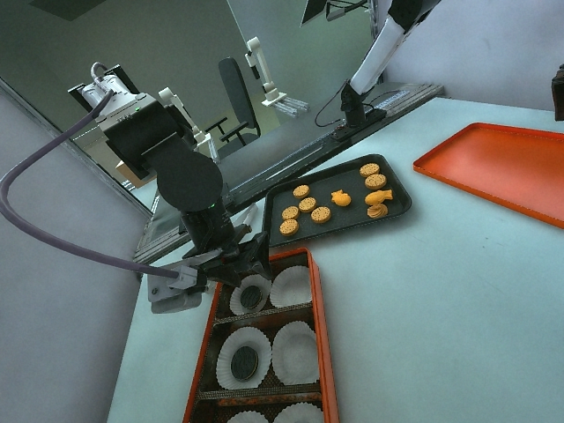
(1) What's the difference between how far the round black cookie at [247, 359] is and how far point [430, 422] is from the camera? Roughly is fine. Spell it out.
Solution: Eleven centimetres.
(2) What's the difference between how far point [376, 75] is and how far the orange fish shaped cookie at [378, 198] is from the camera? Roughly is fine. Spell it out.
Solution: Eleven centimetres.
(3) What's the difference between how far the shallow orange container at [481, 159] is and how far the orange box at [324, 376] is from the camera? Roughly is fine. Spell it out.
Solution: Twenty centimetres.
(4) What's the difference between how far point [424, 136] is and how far point [352, 252] is from the camera? Roughly is fine. Spell it out.
Solution: Sixteen centimetres.
(5) What's the difference between how far the black baking tray at [322, 192] is and how far point [190, 227] is from the camera? Roughly is fine. Spell it out.
Solution: Thirty-three centimetres.
(6) Would you say point [467, 114] lies more than 32 centimetres from where the camera is?
Solution: Yep.
(7) Depth of point [562, 330] from the viewer? Roughly is fine. Spell it out.
Solution: Twenty-five centimetres.
